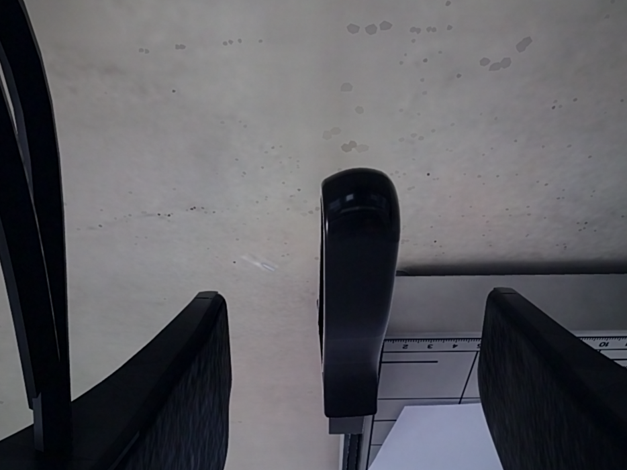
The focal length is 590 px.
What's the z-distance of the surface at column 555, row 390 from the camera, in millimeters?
82 mm
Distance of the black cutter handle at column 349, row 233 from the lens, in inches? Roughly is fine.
5 in
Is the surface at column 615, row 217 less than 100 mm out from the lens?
nope
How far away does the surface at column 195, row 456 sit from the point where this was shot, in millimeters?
91 mm
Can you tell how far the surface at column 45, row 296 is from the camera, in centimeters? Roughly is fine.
6 cm
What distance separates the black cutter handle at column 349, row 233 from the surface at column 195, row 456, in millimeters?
64 mm
